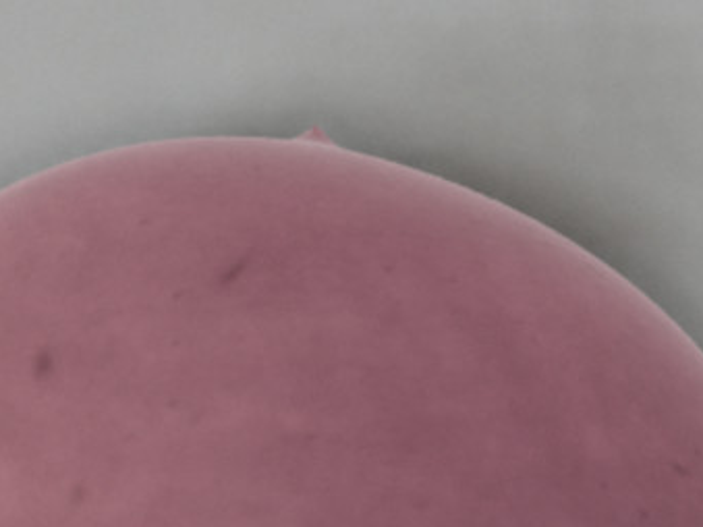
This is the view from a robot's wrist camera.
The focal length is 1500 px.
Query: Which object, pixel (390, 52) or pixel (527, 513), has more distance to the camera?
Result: pixel (390, 52)
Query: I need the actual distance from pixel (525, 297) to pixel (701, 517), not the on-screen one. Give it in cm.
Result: 1.4 cm
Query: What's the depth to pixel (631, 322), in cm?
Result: 8.2 cm
